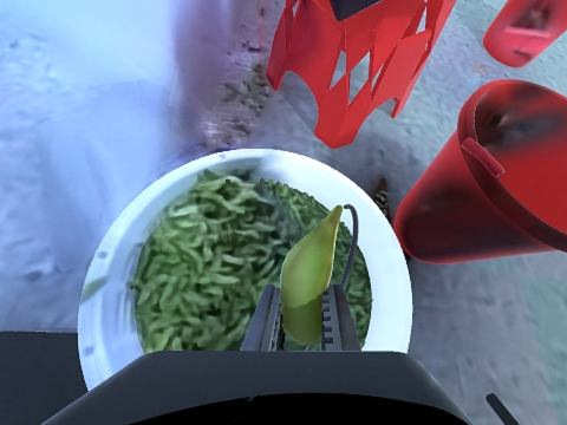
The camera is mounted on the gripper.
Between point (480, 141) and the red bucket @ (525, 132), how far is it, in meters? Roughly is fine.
0.07 m.

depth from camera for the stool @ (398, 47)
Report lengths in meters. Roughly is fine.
0.54 m.

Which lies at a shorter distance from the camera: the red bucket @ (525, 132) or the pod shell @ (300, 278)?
The pod shell.

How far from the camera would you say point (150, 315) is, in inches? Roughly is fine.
15 in.

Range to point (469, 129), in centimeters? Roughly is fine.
34 cm.

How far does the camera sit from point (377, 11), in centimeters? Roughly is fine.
46 cm.

